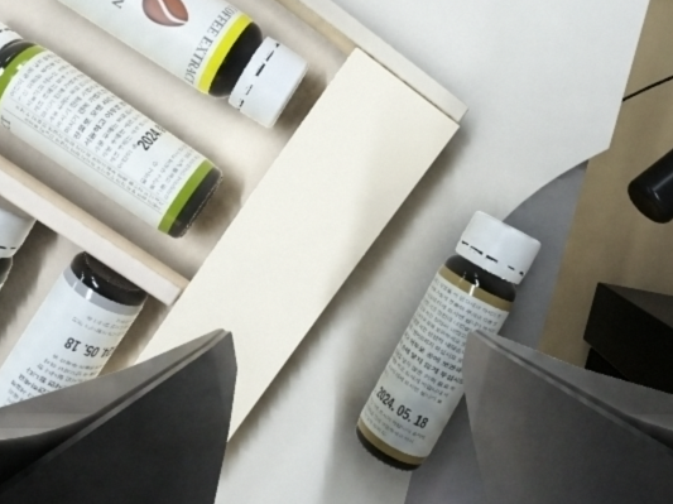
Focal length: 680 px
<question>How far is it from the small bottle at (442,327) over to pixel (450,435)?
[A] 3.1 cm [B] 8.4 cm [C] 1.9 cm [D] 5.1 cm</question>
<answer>D</answer>
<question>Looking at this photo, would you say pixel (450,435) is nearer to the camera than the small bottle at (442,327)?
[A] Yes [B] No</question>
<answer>B</answer>
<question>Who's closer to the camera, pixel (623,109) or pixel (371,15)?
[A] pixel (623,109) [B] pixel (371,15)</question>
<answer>B</answer>
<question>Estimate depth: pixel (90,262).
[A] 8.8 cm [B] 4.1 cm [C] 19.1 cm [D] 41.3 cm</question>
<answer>C</answer>
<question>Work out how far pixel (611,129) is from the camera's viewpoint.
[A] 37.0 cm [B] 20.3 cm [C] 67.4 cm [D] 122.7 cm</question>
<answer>B</answer>
